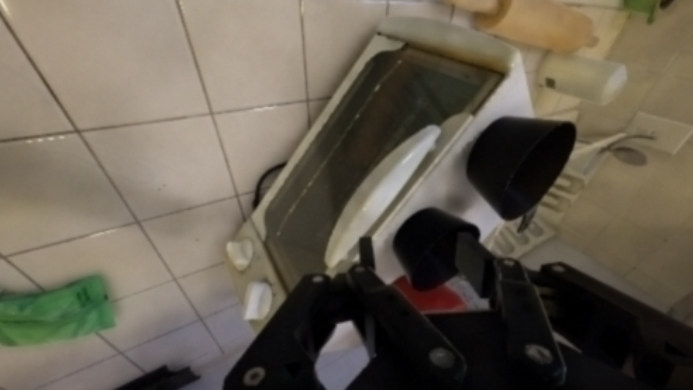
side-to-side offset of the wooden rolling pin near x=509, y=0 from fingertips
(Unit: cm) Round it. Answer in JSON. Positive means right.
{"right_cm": 17}
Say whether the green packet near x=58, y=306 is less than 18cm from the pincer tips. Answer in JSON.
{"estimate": false}
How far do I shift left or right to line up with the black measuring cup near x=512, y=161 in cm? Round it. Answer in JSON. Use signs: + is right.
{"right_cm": 8}
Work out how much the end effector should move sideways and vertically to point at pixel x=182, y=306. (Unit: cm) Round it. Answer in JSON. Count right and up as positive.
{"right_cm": -31, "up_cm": -20}
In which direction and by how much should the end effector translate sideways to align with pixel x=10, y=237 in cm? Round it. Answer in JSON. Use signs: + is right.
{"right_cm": -37}
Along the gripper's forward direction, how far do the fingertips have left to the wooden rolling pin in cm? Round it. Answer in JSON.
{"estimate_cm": 27}
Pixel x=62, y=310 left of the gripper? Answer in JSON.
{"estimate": true}
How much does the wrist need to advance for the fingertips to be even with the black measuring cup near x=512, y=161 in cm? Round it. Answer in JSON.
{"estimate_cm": 4}
